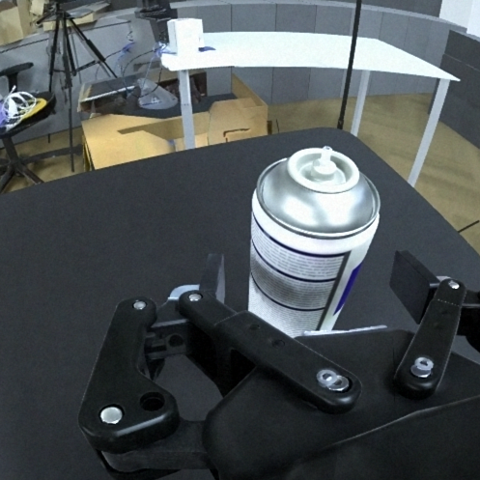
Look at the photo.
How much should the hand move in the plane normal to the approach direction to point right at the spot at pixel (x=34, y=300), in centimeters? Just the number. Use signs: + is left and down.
(24.8, 9.5)
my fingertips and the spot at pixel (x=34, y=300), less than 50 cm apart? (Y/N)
Y.
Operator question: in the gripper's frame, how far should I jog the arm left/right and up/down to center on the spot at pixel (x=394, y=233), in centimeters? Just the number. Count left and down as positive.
(-14.3, 5.7)
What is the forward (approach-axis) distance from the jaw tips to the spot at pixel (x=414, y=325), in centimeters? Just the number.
6.8
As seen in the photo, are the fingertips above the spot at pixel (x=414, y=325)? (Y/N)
Y.
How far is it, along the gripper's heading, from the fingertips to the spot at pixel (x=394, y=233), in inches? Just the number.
7.0
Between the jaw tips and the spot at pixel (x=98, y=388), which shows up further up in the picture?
The jaw tips.
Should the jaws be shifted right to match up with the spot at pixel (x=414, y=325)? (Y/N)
Y.
